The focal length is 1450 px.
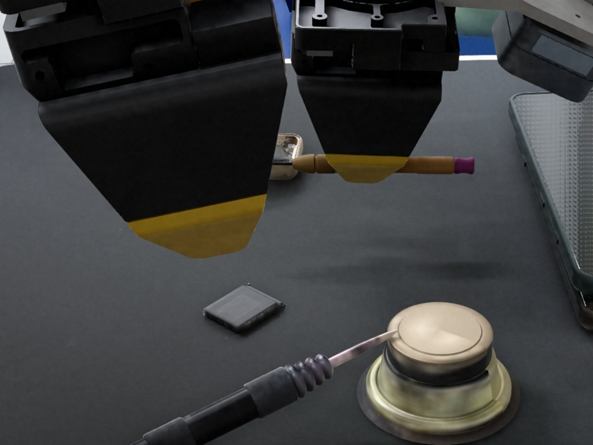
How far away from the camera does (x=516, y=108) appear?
0.731m

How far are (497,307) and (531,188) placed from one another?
104mm

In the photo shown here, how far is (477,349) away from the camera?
0.538 m

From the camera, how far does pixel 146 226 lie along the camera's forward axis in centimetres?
36.4

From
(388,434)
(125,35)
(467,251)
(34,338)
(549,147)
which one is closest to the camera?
(125,35)

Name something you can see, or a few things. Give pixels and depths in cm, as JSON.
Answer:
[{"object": "round stepped container", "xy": [439, 380], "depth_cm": 53.6}, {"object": "black screwdriver", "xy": [282, 391], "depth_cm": 52.6}, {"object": "small dark grey battery", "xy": [233, 306], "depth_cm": 61.2}]

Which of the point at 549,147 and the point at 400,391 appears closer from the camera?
the point at 400,391

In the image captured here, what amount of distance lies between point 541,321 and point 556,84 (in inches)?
3.87

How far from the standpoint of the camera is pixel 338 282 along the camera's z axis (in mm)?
633

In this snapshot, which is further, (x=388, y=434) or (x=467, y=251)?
(x=467, y=251)

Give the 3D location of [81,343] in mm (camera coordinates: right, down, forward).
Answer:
(-89, 50, 599)

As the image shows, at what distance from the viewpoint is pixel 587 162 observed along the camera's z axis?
681 mm

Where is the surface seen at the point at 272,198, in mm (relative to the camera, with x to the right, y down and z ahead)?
(-12, -12, 697)

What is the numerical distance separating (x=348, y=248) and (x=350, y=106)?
0.080 meters

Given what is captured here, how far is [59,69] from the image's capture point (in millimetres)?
353

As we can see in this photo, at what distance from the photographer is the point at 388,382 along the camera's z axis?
549 mm

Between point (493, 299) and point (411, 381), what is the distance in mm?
93

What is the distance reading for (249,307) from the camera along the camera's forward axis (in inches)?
24.06
